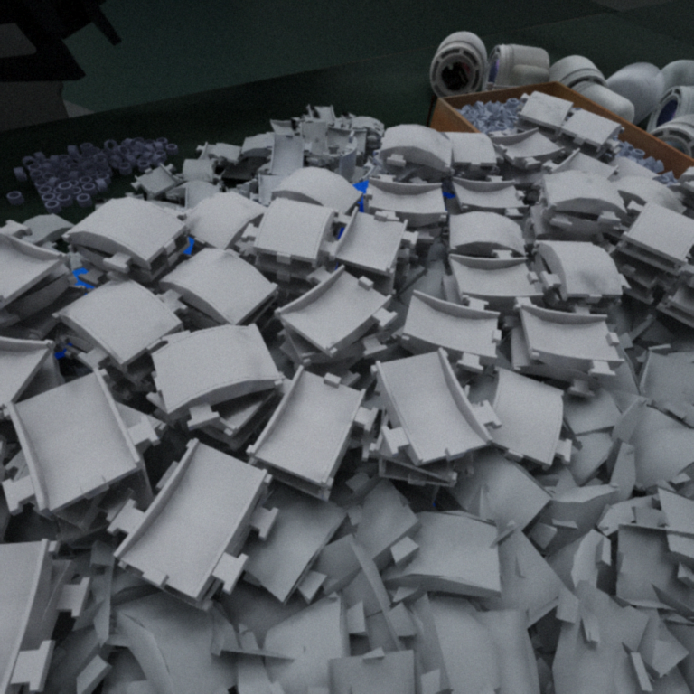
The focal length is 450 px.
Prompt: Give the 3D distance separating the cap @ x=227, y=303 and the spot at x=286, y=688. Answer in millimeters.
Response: My estimate is 98 mm.

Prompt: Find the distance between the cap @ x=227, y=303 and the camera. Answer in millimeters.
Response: I'd say 136 mm.

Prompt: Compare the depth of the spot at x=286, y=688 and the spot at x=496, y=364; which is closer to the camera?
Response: It's the spot at x=286, y=688.

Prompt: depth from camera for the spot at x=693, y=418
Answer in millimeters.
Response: I'd say 156 mm.

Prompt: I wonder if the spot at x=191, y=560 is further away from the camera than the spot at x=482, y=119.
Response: no

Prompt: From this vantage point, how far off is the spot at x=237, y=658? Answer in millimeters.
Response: Approximately 105 mm.

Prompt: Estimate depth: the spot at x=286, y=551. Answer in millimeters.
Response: That's 115 mm.

